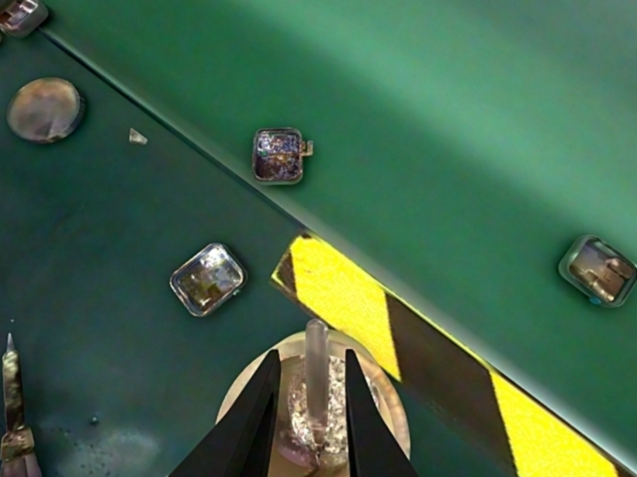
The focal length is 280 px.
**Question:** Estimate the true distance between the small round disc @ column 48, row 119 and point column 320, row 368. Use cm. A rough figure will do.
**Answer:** 28 centimeters

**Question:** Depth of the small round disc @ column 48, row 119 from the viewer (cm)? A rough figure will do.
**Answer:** 23 centimeters

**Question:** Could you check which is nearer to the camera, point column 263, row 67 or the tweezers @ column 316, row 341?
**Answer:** The tweezers @ column 316, row 341

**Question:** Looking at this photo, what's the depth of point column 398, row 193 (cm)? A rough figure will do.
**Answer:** 21 centimeters

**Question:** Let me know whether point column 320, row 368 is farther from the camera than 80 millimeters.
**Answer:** Yes

